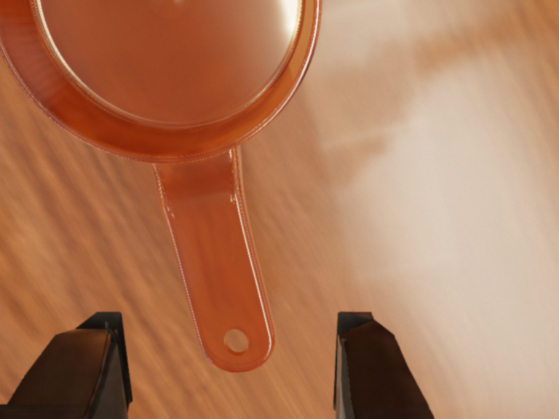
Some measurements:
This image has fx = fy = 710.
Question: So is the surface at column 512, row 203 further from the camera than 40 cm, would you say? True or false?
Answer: false

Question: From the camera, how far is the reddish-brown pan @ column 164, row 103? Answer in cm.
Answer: I'd estimate 20.6 cm.

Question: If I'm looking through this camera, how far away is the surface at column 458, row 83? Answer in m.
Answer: Depth: 0.202 m.

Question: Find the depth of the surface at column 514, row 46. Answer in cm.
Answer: The surface at column 514, row 46 sits about 19.7 cm away.

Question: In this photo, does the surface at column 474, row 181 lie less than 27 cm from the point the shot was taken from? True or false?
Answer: true

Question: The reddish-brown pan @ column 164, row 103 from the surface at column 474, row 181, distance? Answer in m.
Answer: They're about 0.094 m apart.

